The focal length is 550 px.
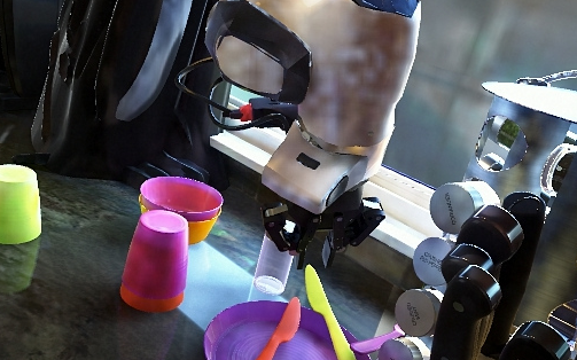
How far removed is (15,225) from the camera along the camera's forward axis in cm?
67.0

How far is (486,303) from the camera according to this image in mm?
228

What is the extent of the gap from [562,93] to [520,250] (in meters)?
0.23

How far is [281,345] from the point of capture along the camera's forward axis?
0.62 metres

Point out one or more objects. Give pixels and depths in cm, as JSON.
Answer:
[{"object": "pink bowl", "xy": [174, 189], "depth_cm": 83.6}, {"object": "yellow-green knife", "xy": [318, 304], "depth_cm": 66.5}, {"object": "black handled knife", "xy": [497, 232], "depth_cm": 23.4}, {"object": "pink cup", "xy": [154, 263], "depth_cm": 60.0}]

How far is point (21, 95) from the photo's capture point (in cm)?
111.0

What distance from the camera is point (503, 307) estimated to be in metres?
0.31

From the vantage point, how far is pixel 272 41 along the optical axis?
17.33 inches

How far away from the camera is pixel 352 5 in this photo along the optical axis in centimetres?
40.0

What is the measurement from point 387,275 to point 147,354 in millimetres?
400

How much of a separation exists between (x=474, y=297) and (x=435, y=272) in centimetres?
26.4

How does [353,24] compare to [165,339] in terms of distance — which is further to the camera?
[165,339]

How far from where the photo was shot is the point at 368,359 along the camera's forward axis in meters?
0.60

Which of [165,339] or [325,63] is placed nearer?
[325,63]

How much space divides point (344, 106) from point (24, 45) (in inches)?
34.25

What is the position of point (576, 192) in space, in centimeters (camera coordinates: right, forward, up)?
(21.5, 42.3, -0.9)

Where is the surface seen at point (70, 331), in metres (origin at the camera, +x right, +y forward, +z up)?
(-0.227, 0.558, -0.159)

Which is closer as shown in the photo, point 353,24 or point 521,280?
point 521,280
